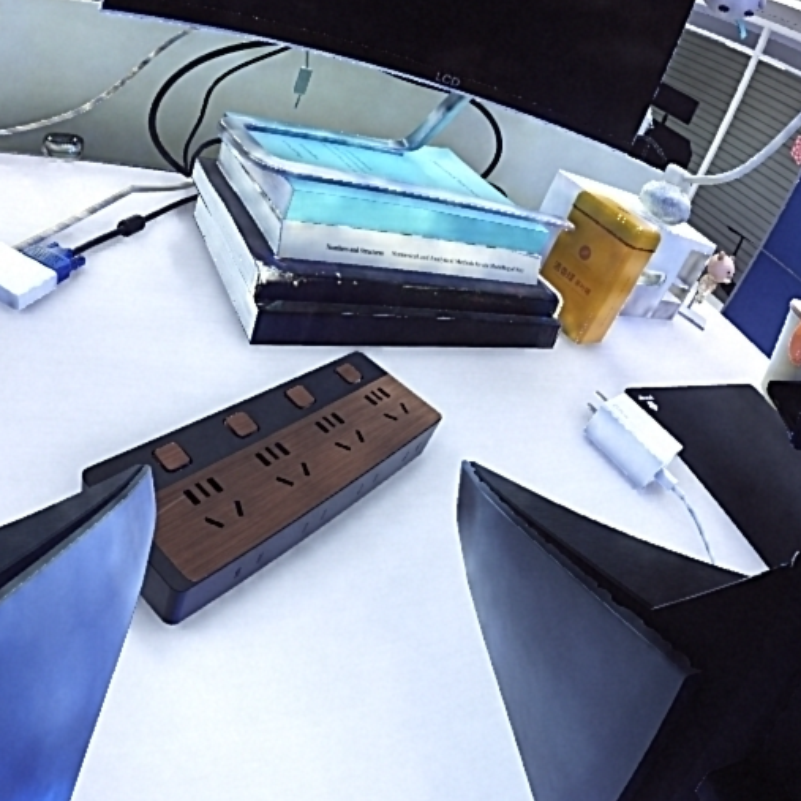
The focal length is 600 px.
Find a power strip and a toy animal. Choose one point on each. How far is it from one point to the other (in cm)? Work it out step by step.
Power strip: at (305, 446), depth ≈ 28.1 cm
Toy animal: at (724, 264), depth ≈ 69.3 cm
Gap in the image plane ≈ 58.6 cm
Depth gap = 69.3 − 28.1 = 41.2 cm
Total distance = √(gap in the image plane² + depth gap²) = √(58.6² + 41.2²) = 71.6 cm
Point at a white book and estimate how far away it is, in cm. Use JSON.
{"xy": [356, 240], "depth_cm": 41.4}
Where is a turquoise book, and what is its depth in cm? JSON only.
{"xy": [409, 212], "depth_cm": 42.3}
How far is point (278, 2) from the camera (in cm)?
34.8
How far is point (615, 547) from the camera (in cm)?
6.1
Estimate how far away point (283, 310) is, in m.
0.38
